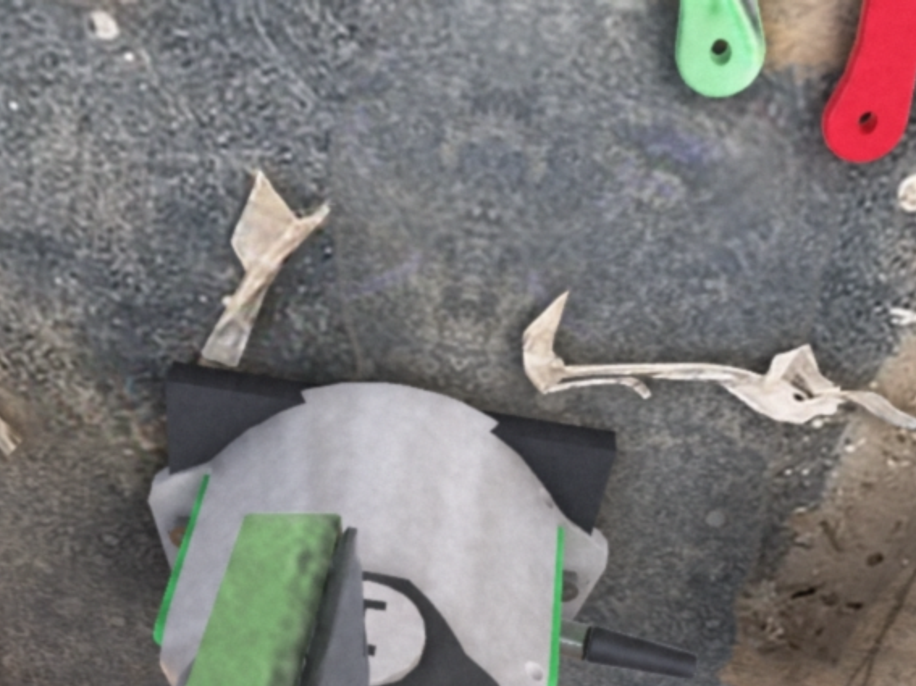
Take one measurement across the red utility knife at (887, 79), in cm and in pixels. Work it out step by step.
Physical span ≈ 2.2 cm
Endpoints: (845, 70), (914, 85)
Apparent span = √((914 − 845)² + (85 − 70)²) = 71 px
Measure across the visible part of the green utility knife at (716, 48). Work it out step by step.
Physical span ≈ 2.7 cm
Endpoints: (675, 48), (765, 48)
Apparent span = 765 − 675 = 90 px
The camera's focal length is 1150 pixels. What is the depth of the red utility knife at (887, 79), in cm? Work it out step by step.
Distance = focal length × physical span / apparent span = 1150 × 2.2 / 71 = 35.6 cm
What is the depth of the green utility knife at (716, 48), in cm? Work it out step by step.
Distance = focal length × physical span / apparent span = 1150 × 2.7 / 90 = 34.5 cm
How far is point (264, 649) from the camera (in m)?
0.07
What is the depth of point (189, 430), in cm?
44.0
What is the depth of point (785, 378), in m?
0.43
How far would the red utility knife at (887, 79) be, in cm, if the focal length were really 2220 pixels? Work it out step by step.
Distance = focal length × physical span / apparent span = 2220 × 2.2 / 71 = 68.8 cm
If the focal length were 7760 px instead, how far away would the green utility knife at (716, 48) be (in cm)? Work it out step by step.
Distance = focal length × physical span / apparent span = 7760 × 2.7 / 90 = 232.8 cm
